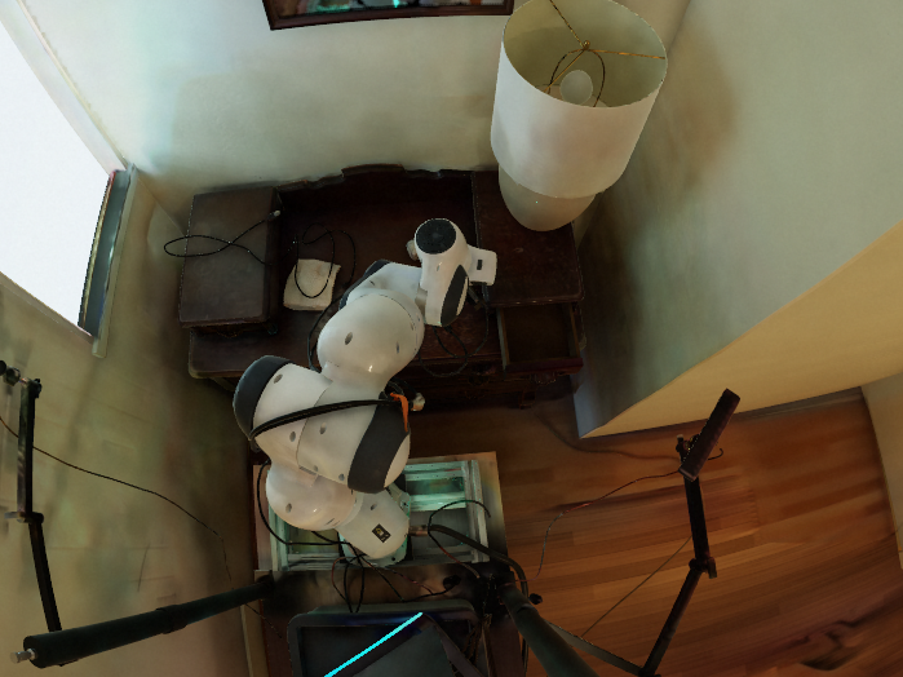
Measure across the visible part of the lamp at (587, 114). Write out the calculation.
True span ≈ 26.7 cm
Edges: (494, 103), (645, 122)
Apparent span = sqrt((645 - 494)^2 + (122 - 103)^2) = 152 px
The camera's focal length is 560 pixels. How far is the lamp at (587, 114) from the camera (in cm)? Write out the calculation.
Depth = focal length * true span / apparent span = 560 * 26.7 / 152 = 98.4 cm
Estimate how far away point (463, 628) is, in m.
0.958
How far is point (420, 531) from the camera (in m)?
1.110
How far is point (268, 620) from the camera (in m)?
1.038
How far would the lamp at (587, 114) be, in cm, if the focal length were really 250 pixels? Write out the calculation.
Depth = focal length * true span / apparent span = 250 * 26.7 / 152 = 43.9 cm
